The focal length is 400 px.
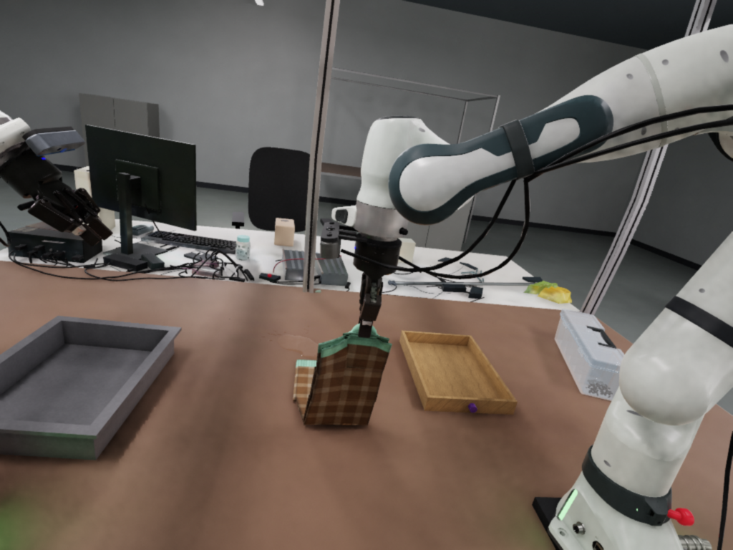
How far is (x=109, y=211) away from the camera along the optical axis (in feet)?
6.109

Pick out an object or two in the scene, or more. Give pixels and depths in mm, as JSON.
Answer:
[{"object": "trousers", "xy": [323, 381], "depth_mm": 775}, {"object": "tub", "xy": [94, 392], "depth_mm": 860}, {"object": "tissue box", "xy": [281, 228], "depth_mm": 1996}, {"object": "clear plastic storage box", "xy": [596, 362], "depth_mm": 1080}, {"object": "screen", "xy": [165, 176], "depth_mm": 1564}]

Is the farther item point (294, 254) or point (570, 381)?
point (294, 254)

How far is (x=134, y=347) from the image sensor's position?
3.338 ft

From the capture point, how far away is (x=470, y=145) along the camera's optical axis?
1.539ft

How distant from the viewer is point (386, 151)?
1.899 ft

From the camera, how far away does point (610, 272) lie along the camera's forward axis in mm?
1594

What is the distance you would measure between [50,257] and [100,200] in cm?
34.1

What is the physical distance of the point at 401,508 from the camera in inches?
27.74

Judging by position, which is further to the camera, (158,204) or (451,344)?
(158,204)

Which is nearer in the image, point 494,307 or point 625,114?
point 625,114

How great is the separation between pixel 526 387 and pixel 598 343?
27.4cm

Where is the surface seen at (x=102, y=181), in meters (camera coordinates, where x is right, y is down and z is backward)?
(-1.101, -0.389, -1.674)

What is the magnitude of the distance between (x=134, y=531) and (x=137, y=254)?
4.165 ft

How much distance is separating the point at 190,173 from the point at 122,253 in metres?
0.444

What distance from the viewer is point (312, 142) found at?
1.327m

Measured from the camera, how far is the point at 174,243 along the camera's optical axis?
1.803m

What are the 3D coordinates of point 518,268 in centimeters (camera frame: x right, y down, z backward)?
(85.1, -3.4, -224.9)
